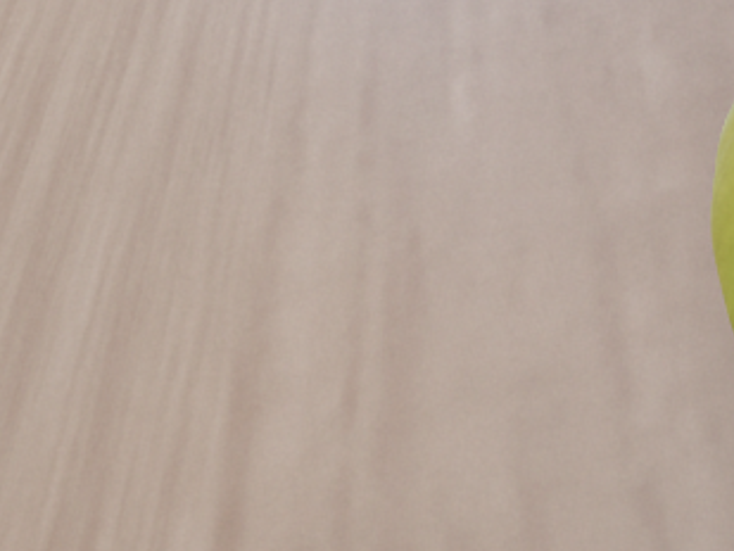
Relative to the camera, point <15, 143> sits at a depth of 16.3 inches.
The distance between the lens and point <606, 533> is 8.7 inches.
The camera sees point <706, 412> at a depth of 9.0 inches.
As far as I can tell, point <649, 229> is 10.4 inches from the camera.
In the depth comparison of point <328, 157> and point <200, 91>, the closer one is point <328, 157>.
Point <286, 355> lies at roughly 11.5 inches from the camera.
